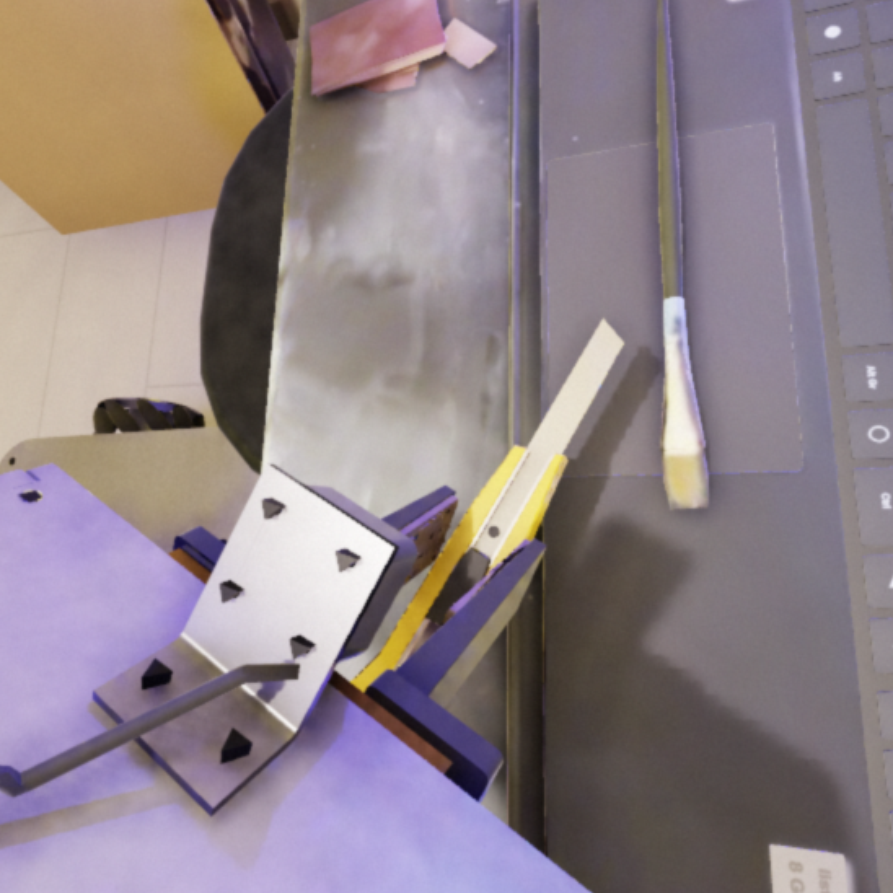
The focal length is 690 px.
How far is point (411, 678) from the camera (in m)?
0.139
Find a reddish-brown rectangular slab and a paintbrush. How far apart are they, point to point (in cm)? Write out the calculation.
Reddish-brown rectangular slab: pixel (362, 51), depth ≈ 34.5 cm
Paintbrush: pixel (688, 440), depth ≈ 22.3 cm
Difference in the image plane ≈ 22.6 cm
Depth difference = 34.5 − 22.3 = 12.2 cm
Straight-line distance = √(difference in the image plane² + depth difference²) = √(22.6² + 12.2²) = 25.7 cm
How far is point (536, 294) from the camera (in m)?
0.273
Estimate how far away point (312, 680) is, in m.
0.108
